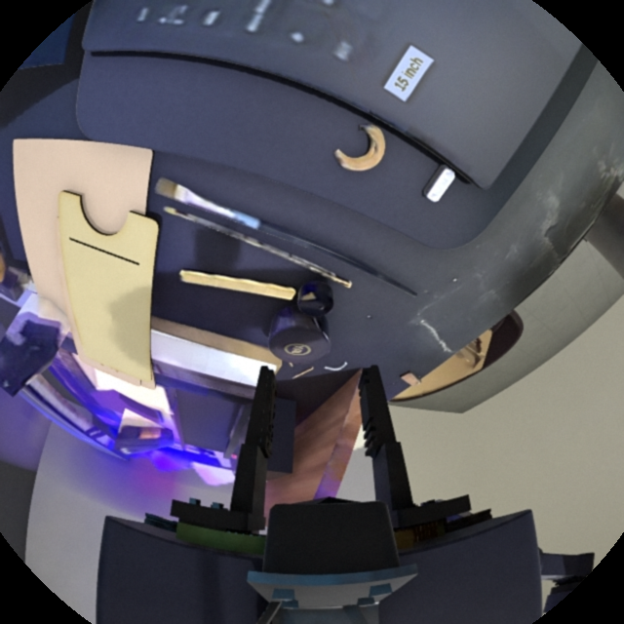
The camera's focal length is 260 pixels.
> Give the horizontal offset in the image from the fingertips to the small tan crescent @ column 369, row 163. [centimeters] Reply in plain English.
The left/right displacement of the small tan crescent @ column 369, row 163 relative to the tool tip is 2.4cm right.
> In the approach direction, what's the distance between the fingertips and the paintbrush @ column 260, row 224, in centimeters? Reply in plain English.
The gripper's remaining advance to be level with the paintbrush @ column 260, row 224 is 8.6cm.
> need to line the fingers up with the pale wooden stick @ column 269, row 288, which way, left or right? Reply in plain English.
With the gripper as reference, the pale wooden stick @ column 269, row 288 sits to the left.
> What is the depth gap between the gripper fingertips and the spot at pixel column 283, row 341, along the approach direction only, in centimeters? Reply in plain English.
The axial distance from the jaws to the spot at pixel column 283, row 341 is 7.2cm.
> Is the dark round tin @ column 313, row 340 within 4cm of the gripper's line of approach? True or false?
false
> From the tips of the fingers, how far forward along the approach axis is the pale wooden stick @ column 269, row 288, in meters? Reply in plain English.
Only counting the approach direction, the pale wooden stick @ column 269, row 288 is forward of the fingertip plane by 0.091m.
